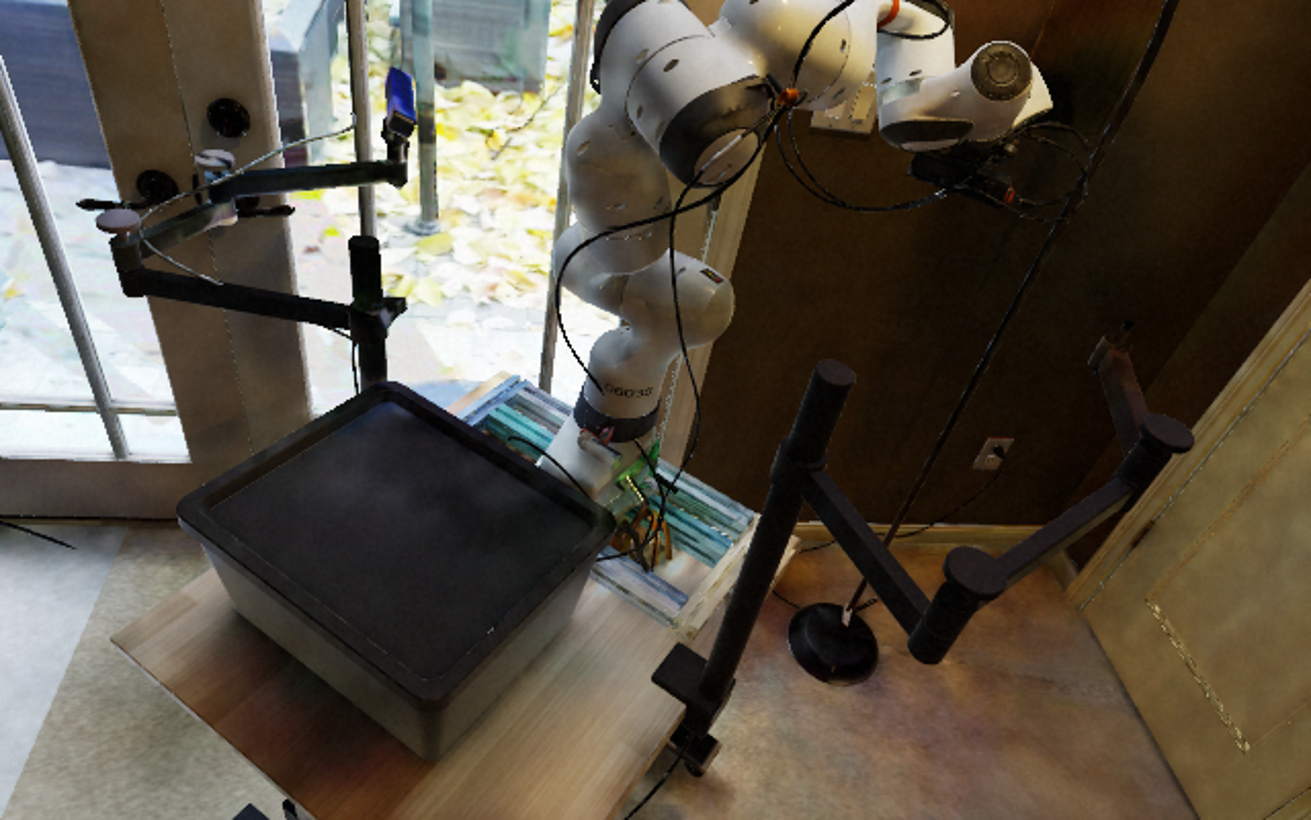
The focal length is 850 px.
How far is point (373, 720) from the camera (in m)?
1.017
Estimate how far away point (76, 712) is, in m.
1.672
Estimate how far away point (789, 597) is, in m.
2.175
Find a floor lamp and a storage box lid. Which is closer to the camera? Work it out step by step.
Floor lamp: pixel (832, 644), depth ≈ 203.4 cm
Storage box lid: pixel (394, 527), depth ≈ 101.2 cm
Compare the depths: 101.2 < 203.4
Answer: storage box lid
